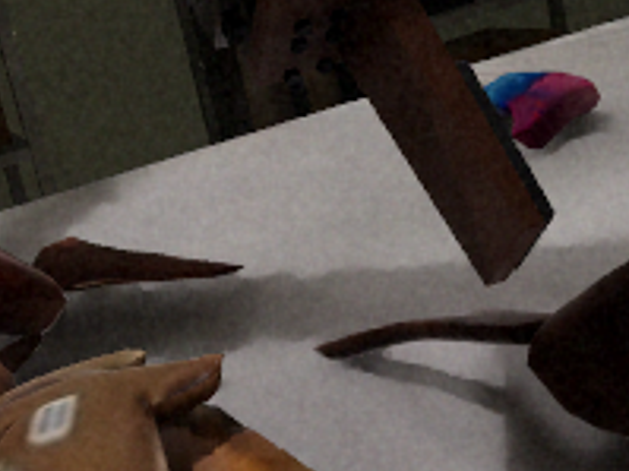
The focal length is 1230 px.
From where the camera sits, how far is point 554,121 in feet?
1.721

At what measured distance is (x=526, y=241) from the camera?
0.231 m

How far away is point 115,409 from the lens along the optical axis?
27.3cm

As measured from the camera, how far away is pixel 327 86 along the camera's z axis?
1116mm

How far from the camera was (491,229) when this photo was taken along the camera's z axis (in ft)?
0.772

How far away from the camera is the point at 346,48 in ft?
0.860

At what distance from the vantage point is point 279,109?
1.100 m

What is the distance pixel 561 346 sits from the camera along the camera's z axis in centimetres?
27.3
